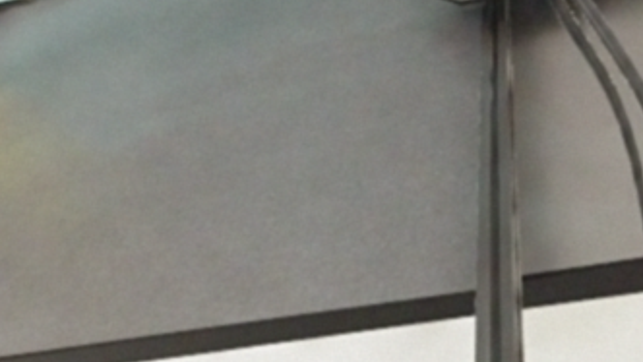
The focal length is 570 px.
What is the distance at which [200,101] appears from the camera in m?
0.608

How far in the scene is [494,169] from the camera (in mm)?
333

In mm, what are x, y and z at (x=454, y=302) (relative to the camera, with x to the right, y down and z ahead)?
(76, 69, 310)

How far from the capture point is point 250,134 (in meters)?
0.520

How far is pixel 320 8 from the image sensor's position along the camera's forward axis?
0.646m

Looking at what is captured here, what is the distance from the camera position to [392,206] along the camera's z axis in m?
0.373

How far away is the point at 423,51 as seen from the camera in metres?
0.499

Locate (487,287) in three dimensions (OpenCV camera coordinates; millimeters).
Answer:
(83, 53, 267)

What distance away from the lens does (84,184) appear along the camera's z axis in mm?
583

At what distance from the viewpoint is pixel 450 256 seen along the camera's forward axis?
318 millimetres

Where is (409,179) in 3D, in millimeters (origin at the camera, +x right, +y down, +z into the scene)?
(63, -1, 385)

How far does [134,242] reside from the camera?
0.477 metres
